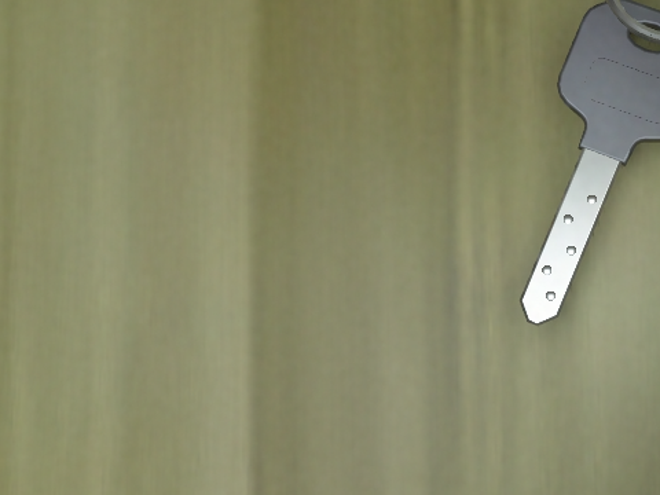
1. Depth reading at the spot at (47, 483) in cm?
around 25 cm
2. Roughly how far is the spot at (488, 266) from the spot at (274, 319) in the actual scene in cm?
around 4 cm
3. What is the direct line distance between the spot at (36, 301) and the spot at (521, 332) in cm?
around 10 cm
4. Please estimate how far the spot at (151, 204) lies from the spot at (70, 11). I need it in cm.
around 4 cm
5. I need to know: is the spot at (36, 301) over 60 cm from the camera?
no
